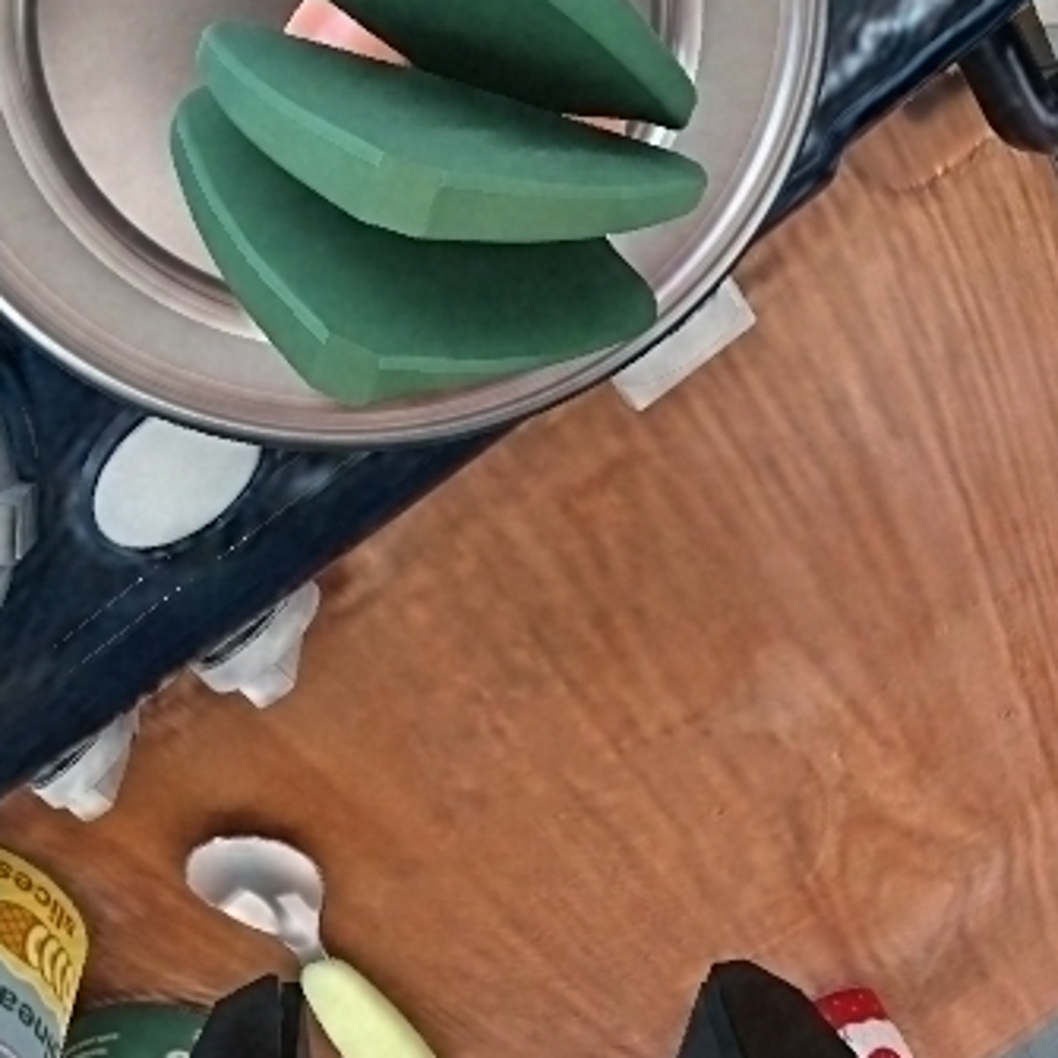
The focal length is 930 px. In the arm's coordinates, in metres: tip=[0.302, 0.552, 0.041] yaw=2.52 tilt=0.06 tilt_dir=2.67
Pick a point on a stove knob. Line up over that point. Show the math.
Stove knob: at (74, 784)
Going straight down, the gripper lands at: (434, 672)
Gap right in the picture ≈ -0.072 m
Gap up in the picture ≈ -0.006 m
Picture right, in the arm's axes = (cos(yaw), sin(yaw)) = (cos(2.52), sin(2.52)) = (-0.813, 0.582)
Picture up, in the arm's axes = (-sin(yaw), cos(yaw)) = (-0.582, -0.813)
Move = gap right · picture right + gap up · picture up = -0.072 · (-0.813, 0.582) + (-0.006) · (-0.582, -0.813) = (0.062, -0.037) m
Goal = tip + move = (0.302, 0.552) + (0.062, -0.037) = (0.364, 0.515) m
Distance to move = √(0.062² + (-0.037)²) = 0.072 m
Lined up already (within 0.02 m)? 0.072 ≥ 0.02, so no
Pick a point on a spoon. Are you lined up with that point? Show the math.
Spoon: at (361, 1012)
Going straight down, the gripper lands at: (434, 672)
Gap right in the picture ≈ -0.019 m
Gap up in the picture ≈ -0.099 m
Picture right, in the arm's axes = (cos(yaw), sin(yaw)) = (cos(2.52), sin(2.52)) = (-0.813, 0.582)
Picture up, in the arm's axes = (-sin(yaw), cos(yaw)) = (-0.582, -0.813)
Move = gap right · picture right + gap up · picture up = -0.019 · (-0.813, 0.582) + (-0.099) · (-0.582, -0.813) = (0.073, 0.069) m
Goal = tip + move = (0.302, 0.552) + (0.073, 0.069) = (0.375, 0.621) m
Distance to move = √(0.073² + 0.069²) = 0.100 m
Lined up (within 0.02 m)? 0.100 ≥ 0.02, so no
